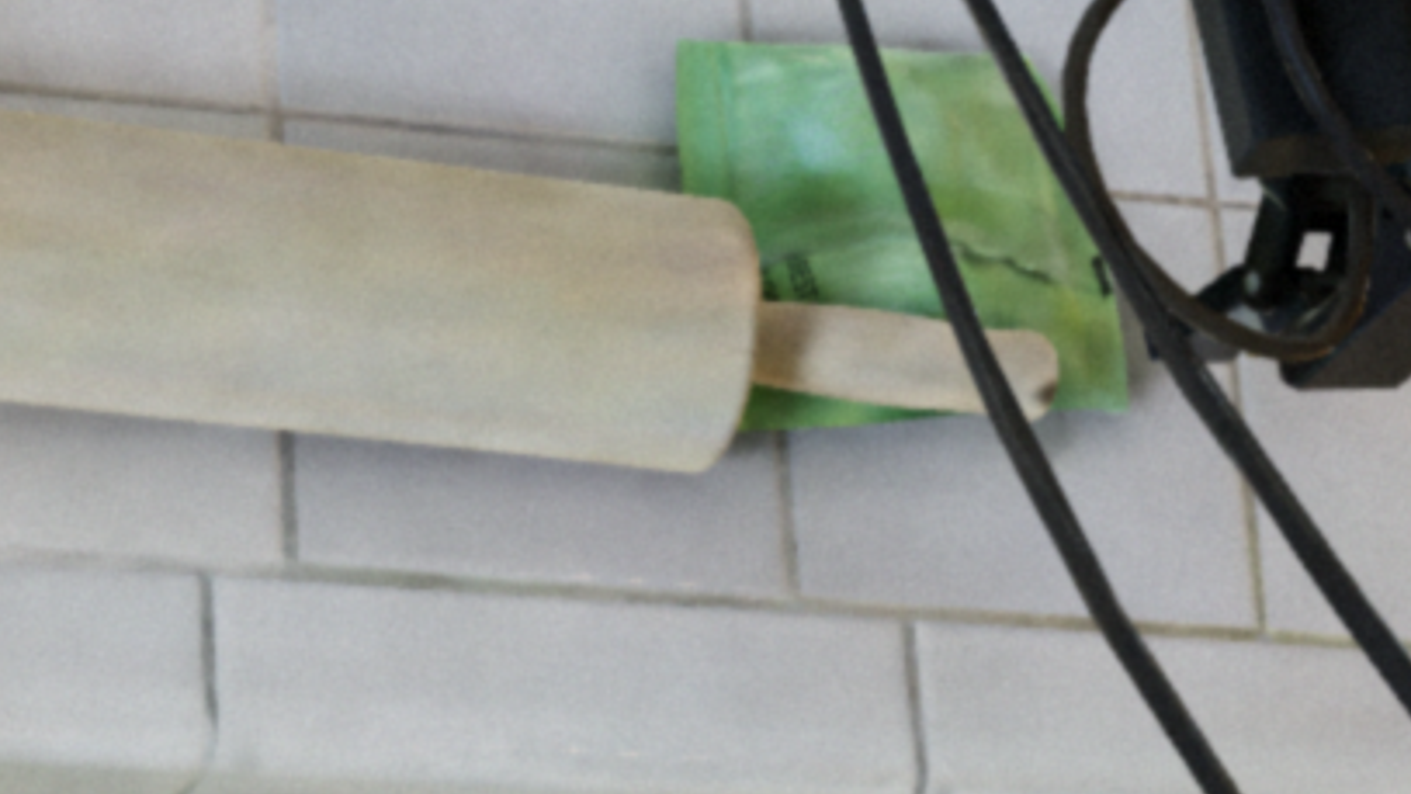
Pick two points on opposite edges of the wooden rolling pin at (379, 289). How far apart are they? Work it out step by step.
Actual size ~ 5.7 cm
Edges: (364, 436), (394, 160)
Apparent size = sqrt((394 - 364)**2 + (436 - 160)**2) = 278 px
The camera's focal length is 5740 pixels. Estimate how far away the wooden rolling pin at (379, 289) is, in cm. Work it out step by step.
Depth = focal length * actual size / apparent size = 5740 * 5.7 / 278 = 117.7 cm
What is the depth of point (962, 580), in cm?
124.3
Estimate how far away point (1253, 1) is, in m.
1.058
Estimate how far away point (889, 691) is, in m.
1.224
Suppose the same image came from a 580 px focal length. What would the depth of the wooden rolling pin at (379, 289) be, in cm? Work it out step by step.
Depth = focal length * actual size / apparent size = 580 * 5.7 / 278 = 11.9 cm
